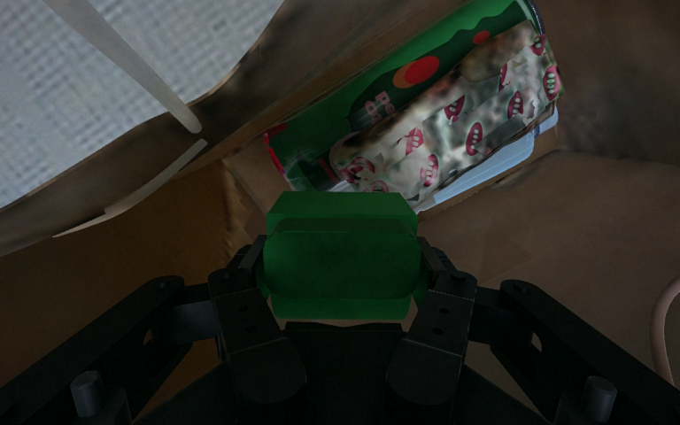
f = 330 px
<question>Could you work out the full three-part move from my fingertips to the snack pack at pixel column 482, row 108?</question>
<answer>right: 9.2 centimetres, up: 6.7 centimetres and forward: 8.0 centimetres</answer>
